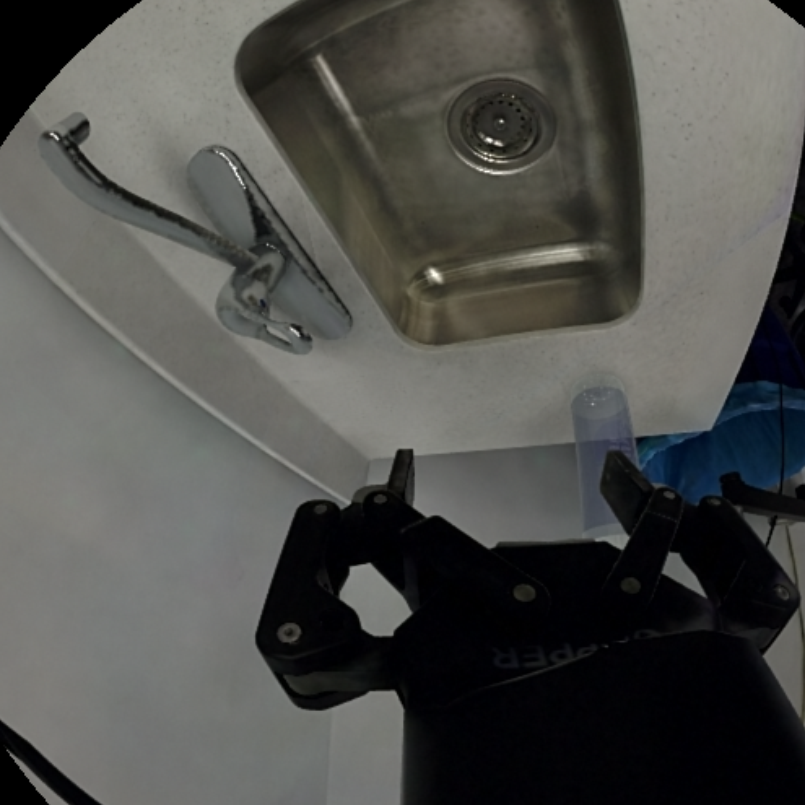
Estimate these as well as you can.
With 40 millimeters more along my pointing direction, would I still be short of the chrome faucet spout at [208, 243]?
yes
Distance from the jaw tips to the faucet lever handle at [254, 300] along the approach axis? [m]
0.109 meters
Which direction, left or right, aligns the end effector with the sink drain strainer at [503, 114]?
right
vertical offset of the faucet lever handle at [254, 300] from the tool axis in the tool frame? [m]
up 0.074 meters
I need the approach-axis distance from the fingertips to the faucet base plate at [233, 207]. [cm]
14.6 centimeters
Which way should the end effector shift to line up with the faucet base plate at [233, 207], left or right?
left
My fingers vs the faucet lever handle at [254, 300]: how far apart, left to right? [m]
left 0.172 meters
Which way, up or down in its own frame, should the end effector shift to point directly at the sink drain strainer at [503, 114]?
up
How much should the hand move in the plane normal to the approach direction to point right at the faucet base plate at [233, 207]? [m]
left 0.210 meters, then up 0.160 meters
